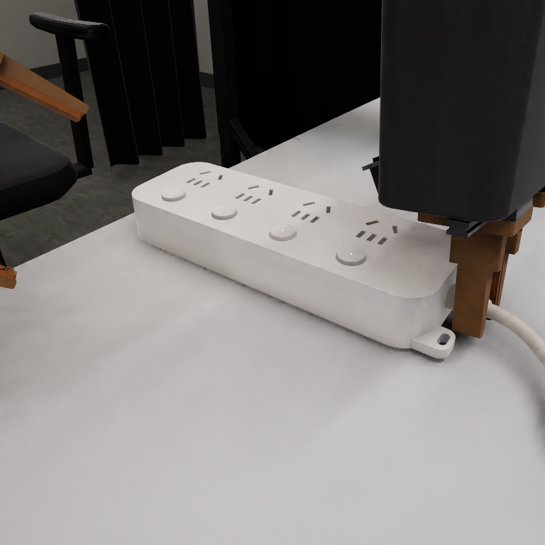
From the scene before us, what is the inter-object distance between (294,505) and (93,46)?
2.107 meters

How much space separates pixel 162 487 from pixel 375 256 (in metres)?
0.143

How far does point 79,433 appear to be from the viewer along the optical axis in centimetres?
20.5

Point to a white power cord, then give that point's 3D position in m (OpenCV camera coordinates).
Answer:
(503, 318), at (0.106, 0.021, 0.230)

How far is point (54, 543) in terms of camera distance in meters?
0.168

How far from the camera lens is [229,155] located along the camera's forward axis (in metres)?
1.795

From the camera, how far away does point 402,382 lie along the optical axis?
0.224 m

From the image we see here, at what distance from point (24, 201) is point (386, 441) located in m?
0.904

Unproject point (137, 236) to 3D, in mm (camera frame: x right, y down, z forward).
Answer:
(-91, -24, 335)

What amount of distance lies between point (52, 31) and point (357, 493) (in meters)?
1.033

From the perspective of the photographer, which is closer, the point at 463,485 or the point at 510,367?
the point at 463,485

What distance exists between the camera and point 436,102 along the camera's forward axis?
15.1 cm

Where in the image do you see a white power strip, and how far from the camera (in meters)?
[394, 267], 0.241 meters

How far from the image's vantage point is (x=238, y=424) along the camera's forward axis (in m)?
0.207

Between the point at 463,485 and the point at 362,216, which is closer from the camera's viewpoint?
the point at 463,485

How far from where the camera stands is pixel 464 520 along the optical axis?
0.172 metres

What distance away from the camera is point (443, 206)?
16.1 centimetres

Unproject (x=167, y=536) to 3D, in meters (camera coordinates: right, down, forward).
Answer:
(-0.035, 0.090, 0.169)

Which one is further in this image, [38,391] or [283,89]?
[283,89]
